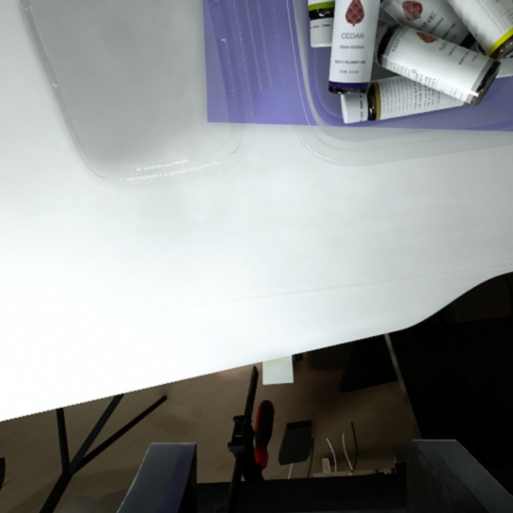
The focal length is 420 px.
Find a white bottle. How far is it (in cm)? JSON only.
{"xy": [363, 23], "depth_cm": 22.5}
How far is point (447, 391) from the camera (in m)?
0.609
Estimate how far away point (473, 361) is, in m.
0.721
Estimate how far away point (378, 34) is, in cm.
24.2
